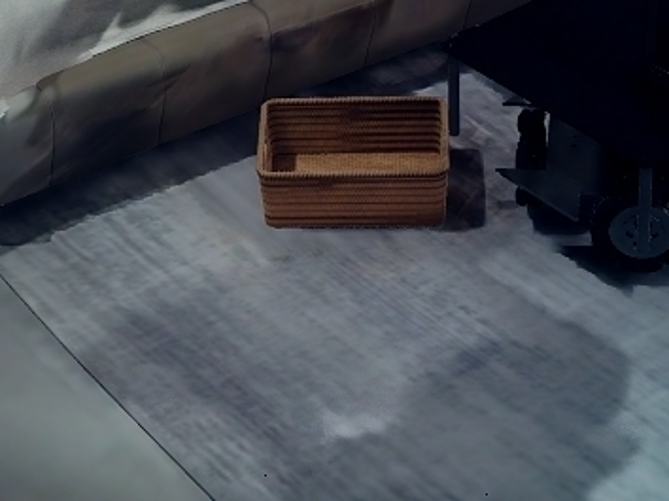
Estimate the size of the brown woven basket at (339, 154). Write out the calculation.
Physical size ≈ 34.4 cm
Edge pixels: (257, 163), (449, 160)
Size in the image = √((449 − 257)² + (163 − 160)²) = 192 px
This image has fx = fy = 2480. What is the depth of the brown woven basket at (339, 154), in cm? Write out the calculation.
Depth = focal length × physical size ÷ size in the image = 2480 × 34.4 ÷ 192 = 444.3 cm
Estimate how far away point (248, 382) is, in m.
4.095
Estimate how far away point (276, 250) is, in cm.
439.3
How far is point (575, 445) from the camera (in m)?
3.891
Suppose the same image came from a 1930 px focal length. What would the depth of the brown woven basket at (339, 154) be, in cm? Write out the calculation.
Depth = focal length × physical size ÷ size in the image = 1930 × 34.4 ÷ 192 = 345.8 cm
